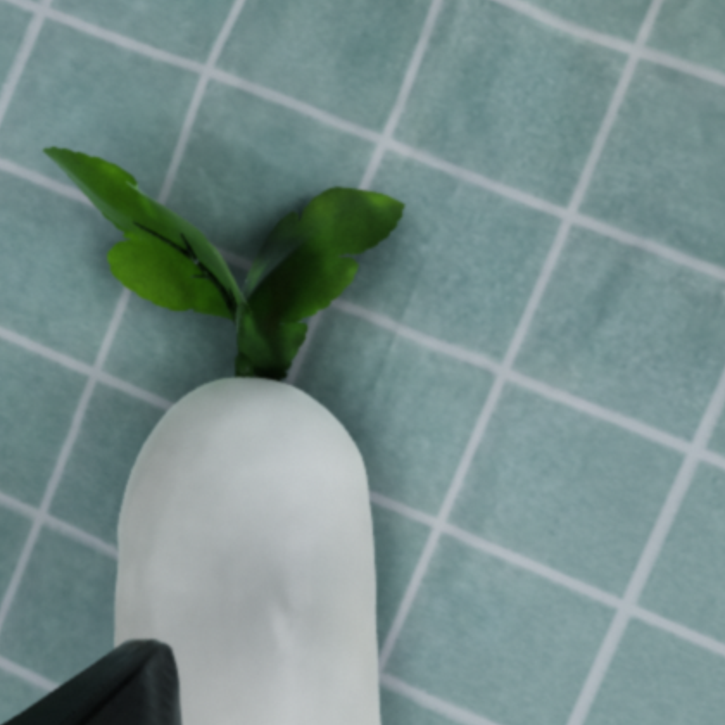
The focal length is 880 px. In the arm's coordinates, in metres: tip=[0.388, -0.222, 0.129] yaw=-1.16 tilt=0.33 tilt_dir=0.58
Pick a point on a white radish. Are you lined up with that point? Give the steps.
White radish: at (239, 567)
Spot straight below the gripper: (506, 580)
Gap right in the image ≈ -0.050 m
Gap up in the image ≈ 0.009 m
Image right, in the arm's axes = (cos(yaw), sin(yaw)) = (cos(-1.16), sin(-1.16)) = (0.399, -0.917)
Image up, in the arm's axes = (-sin(yaw), cos(yaw)) = (0.917, 0.399)
Move = gap right × image right + gap up × image up = -0.050 × (0.399, -0.917) + 0.009 × (0.917, 0.399) = (-0.012, 0.049) m
Goal = tip + move = (0.388, -0.222) + (-0.012, 0.049) = (0.376, -0.173) m
Distance to move = √((-0.012)² + 0.049²) = 0.050 m
Lined up (within 0.02 m)? 0.050 ≥ 0.02, so no
